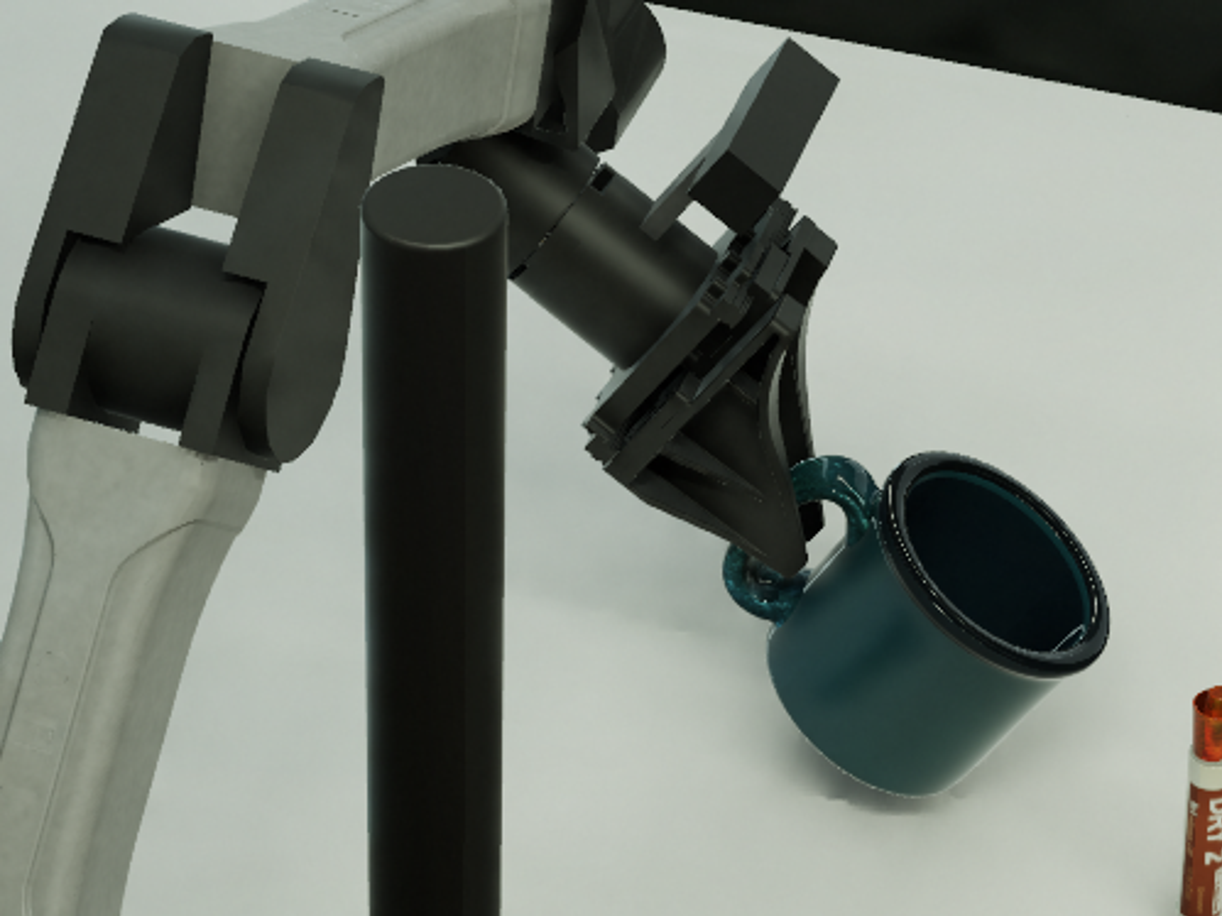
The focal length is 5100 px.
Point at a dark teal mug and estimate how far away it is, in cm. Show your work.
Position in the image: (975, 552)
Opposite edges: (783, 705), (1028, 489)
Size in pixels = √((1028 − 783)² + (705 − 489)²) = 327 px
True size ≈ 12.7 cm
Distance = focal length × true size / size in pixels = 5100 × 12.7 / 327 = 198.1 cm
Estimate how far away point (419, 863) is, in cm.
95.2
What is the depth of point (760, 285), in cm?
185.2
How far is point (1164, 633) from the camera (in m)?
2.05
